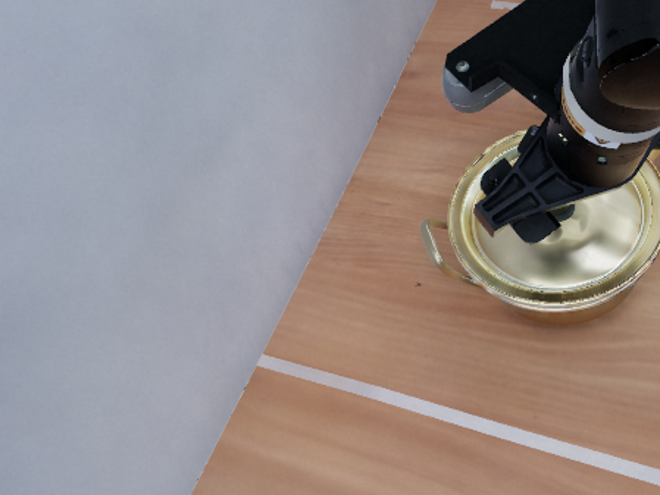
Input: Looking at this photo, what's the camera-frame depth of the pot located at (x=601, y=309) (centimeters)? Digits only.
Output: 60
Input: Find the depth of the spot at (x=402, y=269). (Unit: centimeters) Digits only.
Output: 71
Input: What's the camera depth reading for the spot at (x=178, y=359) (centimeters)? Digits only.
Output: 61
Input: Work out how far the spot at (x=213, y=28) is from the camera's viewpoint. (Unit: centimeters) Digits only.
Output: 56
